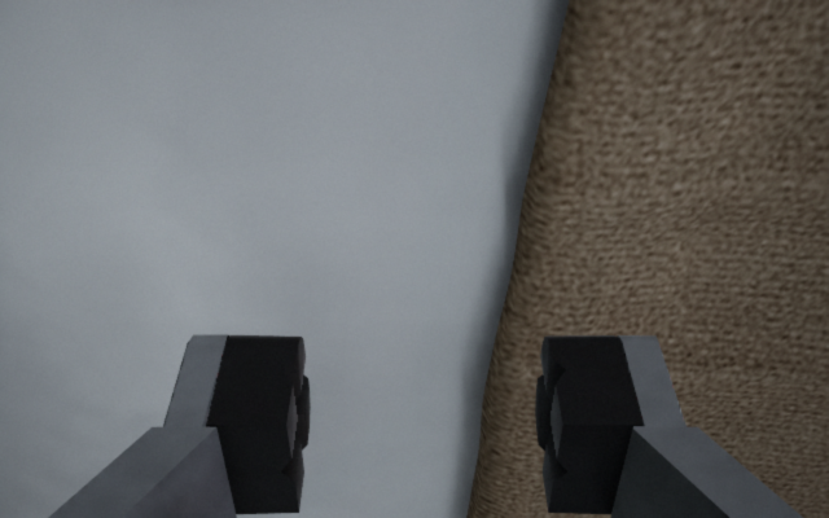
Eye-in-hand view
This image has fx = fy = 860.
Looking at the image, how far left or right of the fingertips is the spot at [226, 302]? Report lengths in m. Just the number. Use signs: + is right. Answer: -0.052
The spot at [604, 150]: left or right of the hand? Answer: right
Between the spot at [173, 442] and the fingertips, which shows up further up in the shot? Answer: the fingertips
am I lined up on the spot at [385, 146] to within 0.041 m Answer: yes
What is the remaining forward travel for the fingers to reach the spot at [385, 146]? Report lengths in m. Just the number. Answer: 0.085
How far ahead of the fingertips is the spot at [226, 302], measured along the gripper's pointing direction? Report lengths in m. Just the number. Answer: 0.086
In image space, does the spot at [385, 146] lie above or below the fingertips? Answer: above
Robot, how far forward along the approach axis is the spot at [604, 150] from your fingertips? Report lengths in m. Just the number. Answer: 0.073
